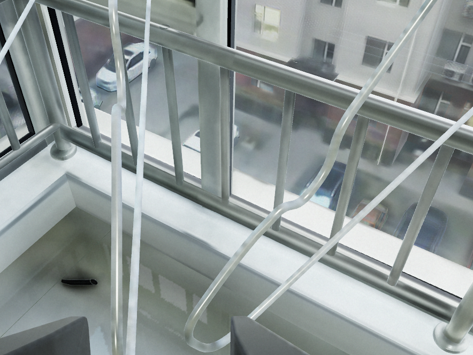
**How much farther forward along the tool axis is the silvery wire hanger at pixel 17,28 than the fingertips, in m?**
I'd say 0.233 m.

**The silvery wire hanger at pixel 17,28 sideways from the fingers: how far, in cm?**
10.3 cm left to line up with the silvery wire hanger at pixel 17,28.

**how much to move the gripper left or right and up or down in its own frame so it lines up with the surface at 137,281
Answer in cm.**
The sideways and vertical offset from the gripper's axis to the surface at 137,281 is 1.7 cm left and 2.5 cm down.

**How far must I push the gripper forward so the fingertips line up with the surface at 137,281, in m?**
0.079 m from the fingertips.

